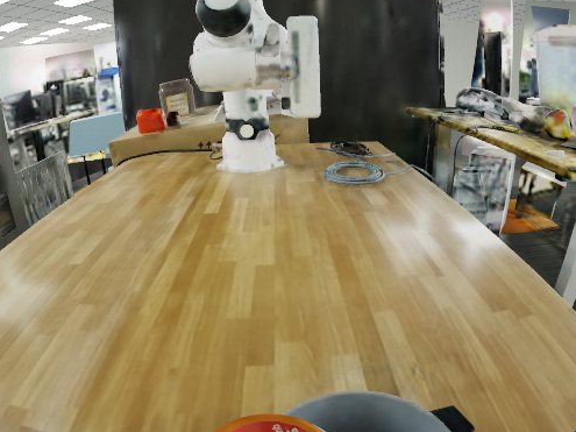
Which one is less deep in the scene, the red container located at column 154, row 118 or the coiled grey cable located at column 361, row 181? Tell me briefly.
Looks like the coiled grey cable.
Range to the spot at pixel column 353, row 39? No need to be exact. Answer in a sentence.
It's roughly 164cm from the lens.
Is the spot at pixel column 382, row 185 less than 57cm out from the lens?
no
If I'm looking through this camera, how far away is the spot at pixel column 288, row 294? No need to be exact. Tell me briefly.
Roughly 42cm.
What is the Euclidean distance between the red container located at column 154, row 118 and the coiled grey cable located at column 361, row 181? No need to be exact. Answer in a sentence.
It's about 86cm.
